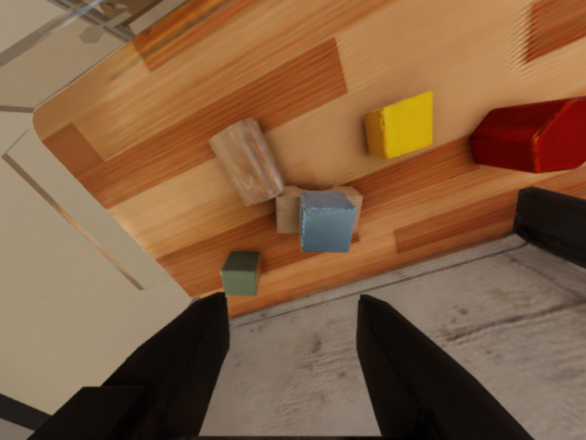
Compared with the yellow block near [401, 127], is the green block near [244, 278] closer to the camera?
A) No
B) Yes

A

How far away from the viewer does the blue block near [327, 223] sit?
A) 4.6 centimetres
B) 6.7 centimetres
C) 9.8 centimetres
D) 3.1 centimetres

C

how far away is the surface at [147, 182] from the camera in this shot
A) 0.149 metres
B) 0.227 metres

A

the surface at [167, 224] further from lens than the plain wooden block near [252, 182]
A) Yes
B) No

A

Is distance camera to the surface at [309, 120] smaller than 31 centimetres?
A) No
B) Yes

B

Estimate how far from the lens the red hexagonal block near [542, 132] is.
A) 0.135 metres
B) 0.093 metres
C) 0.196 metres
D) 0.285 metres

B

